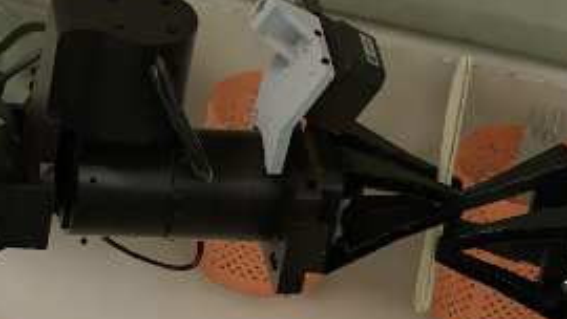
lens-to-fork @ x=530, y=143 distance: 2.34 m.
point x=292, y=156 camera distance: 1.93 m.
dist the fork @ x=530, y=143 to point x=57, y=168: 0.49 m.
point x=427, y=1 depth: 2.43 m.
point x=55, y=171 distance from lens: 1.93 m.
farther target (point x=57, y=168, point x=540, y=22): Point x=540, y=22.
